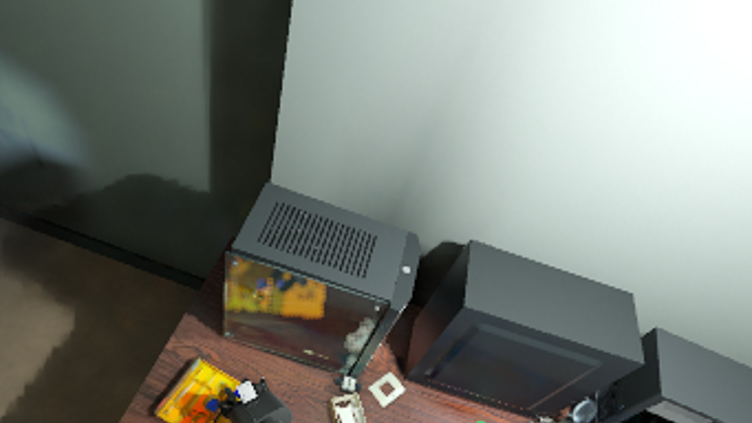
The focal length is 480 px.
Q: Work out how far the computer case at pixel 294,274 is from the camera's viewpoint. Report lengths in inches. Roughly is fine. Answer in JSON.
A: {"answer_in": 36}
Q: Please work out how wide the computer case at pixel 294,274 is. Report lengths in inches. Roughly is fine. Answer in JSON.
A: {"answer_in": 14}
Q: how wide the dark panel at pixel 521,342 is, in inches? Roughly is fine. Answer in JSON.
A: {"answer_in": 19}
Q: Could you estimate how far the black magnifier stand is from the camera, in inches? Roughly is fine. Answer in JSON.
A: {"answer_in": 42}
